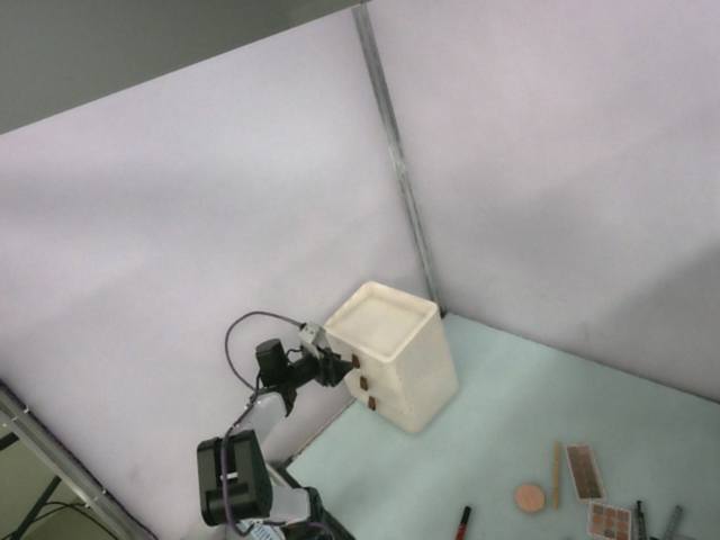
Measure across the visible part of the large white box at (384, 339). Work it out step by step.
Actual span ≈ 37.8 cm
Edge pixels: (346, 301), (447, 402)
Span in pixels = √((447 - 346)² + (402 - 301)²) = 143 px
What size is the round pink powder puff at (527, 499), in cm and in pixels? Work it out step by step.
Actual span ≈ 5.7 cm
Edge pixels: (520, 507), (539, 488)
Span in pixels = √((539 - 520)² + (507 - 488)²) = 27 px
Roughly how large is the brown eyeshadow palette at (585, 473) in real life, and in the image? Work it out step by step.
Actual span ≈ 12.3 cm
Edge pixels: (578, 444), (592, 501)
Span in pixels = √((592 - 578)² + (501 - 444)²) = 59 px
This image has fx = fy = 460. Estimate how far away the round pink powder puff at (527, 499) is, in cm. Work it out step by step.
Depth = focal length × actual span / span in pixels = 460 × 5.7 / 27 = 97.1 cm
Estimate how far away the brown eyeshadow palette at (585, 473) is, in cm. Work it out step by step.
Depth = focal length × actual span / span in pixels = 460 × 12.3 / 59 = 95.9 cm
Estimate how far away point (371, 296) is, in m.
1.291
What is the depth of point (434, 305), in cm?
111.0
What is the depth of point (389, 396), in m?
1.121
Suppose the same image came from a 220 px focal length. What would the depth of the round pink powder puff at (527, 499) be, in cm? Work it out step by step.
Depth = focal length × actual span / span in pixels = 220 × 5.7 / 27 = 46.4 cm
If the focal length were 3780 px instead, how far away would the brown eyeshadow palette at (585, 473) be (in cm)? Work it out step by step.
Depth = focal length × actual span / span in pixels = 3780 × 12.3 / 59 = 788.0 cm
